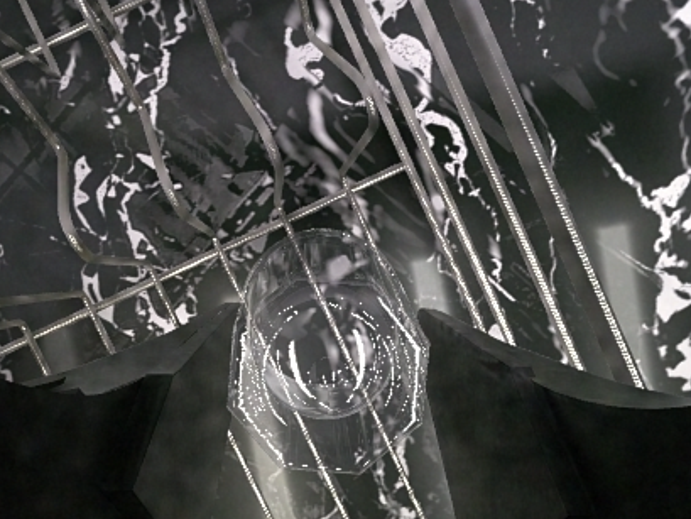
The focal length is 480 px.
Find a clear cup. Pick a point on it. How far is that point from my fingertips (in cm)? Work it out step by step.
Where the fingertips would meet: pixel (327, 306), depth ≈ 12.9 cm
Clear cup: pixel (367, 360), depth ≈ 11.0 cm
Forward = object depth − fingertip depth = 11.0 − 12.9 = -1.9 cm
Right of the fingertips ≈ 0.9 cm
Down from the fingertips ≈ 1.0 cm
Total distance = √(forward² + right² + down²) = √((-1.9)² + 0.9² + 1.0²) = 2.3 cm
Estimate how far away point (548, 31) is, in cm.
22.8
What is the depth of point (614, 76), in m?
0.229
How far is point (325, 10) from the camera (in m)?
0.227
